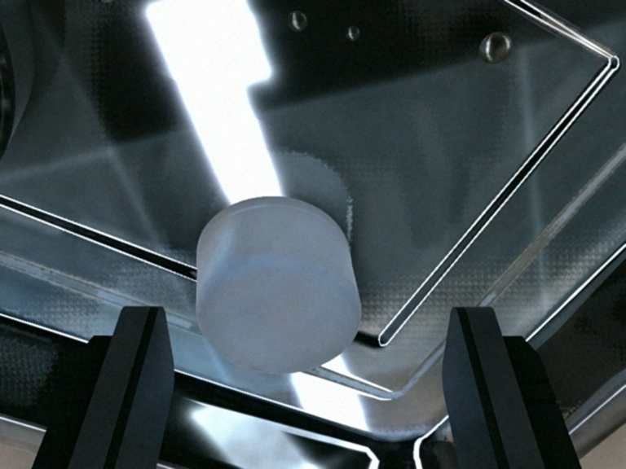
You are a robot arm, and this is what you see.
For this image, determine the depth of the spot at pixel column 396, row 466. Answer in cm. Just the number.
18.5

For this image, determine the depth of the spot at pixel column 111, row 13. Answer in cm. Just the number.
11.6

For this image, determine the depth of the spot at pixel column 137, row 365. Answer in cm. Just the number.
11.5

